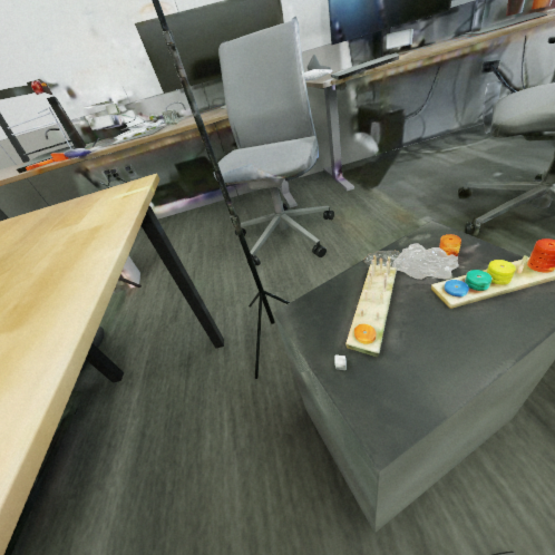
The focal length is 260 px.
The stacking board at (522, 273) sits fifty-one centimetres from the camera.
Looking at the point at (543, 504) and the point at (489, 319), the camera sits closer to the point at (489, 319).
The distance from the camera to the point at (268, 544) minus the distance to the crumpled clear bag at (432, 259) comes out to nineteen centimetres.
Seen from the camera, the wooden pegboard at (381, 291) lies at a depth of fifty-five centimetres.
